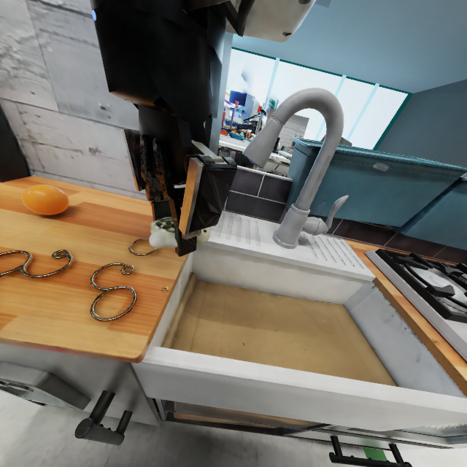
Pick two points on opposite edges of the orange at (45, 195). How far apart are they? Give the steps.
True span ≈ 4.0 cm
Opposite edges: (45, 184), (45, 214)
Apparent span = 214 - 184 = 30 px
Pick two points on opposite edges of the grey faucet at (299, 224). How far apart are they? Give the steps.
True span ≈ 7.9 cm
Opposite edges: (285, 247), (309, 209)
Apparent span = sqrt((309 - 285)^2 + (247 - 209)^2) = 45 px
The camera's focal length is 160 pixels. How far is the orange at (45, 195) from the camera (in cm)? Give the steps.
Distance = focal length * true span / apparent span = 160 * 4.0 / 30 = 21.3 cm
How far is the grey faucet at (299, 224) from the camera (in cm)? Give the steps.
Distance = focal length * true span / apparent span = 160 * 7.9 / 45 = 28.1 cm
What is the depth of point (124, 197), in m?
0.310
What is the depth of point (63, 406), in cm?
25.2
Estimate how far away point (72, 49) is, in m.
0.207
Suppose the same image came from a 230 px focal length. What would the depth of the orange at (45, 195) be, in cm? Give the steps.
Distance = focal length * true span / apparent span = 230 * 4.0 / 30 = 30.7 cm
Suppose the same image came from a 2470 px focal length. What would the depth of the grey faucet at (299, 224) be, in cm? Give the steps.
Distance = focal length * true span / apparent span = 2470 * 7.9 / 45 = 433.6 cm
